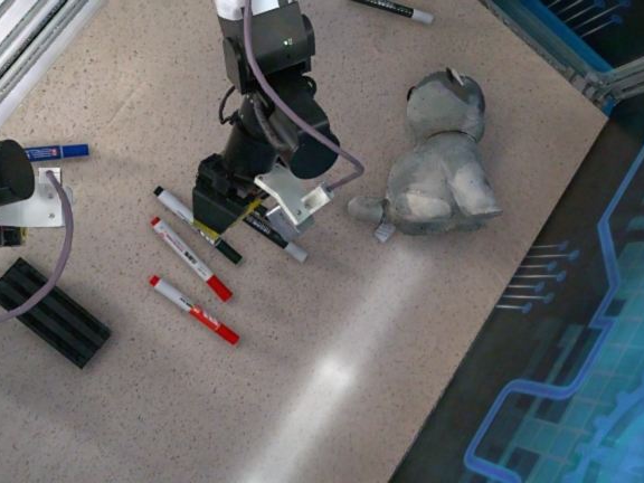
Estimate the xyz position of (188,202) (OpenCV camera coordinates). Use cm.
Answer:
(-17.9, -5.2, 115.5)

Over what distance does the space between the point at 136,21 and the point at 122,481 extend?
601 millimetres

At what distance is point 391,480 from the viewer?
1.220 meters

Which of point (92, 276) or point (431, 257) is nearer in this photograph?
point (92, 276)

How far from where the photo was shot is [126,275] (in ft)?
3.692

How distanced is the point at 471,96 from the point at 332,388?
0.449 meters

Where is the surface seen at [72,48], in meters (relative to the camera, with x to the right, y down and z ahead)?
(-0.323, -0.250, 1.122)

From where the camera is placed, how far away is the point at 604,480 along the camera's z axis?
856 mm

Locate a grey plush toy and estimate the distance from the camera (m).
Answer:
[462, 193], 1.151 m

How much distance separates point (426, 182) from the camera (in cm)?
117.5

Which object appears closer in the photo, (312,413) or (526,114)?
(312,413)

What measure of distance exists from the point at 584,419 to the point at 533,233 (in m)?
0.429

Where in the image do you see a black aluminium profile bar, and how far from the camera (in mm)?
(60, 311), 1079 mm

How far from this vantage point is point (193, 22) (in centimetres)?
117.2

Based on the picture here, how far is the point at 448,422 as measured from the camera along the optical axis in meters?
1.189

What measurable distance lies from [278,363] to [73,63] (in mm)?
481

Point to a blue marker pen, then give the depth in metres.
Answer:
(35, 155), 1.082 metres

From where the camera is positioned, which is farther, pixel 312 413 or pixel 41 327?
pixel 312 413

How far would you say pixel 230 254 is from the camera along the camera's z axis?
115.3 centimetres

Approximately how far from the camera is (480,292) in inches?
50.41
